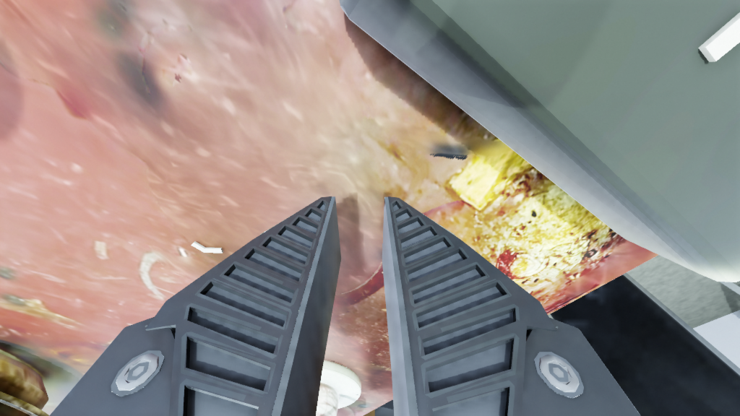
the point at (47, 61) left-right offset relative to the gripper (inches): 5.9 to the left
the point at (725, 52) lateral side vs the fingertips: right
the point at (246, 66) horizontal offset from tool tip (inches): 2.2 to the left
jaw tips to the point at (246, 66) forward along the gripper's axis (inches): 2.6
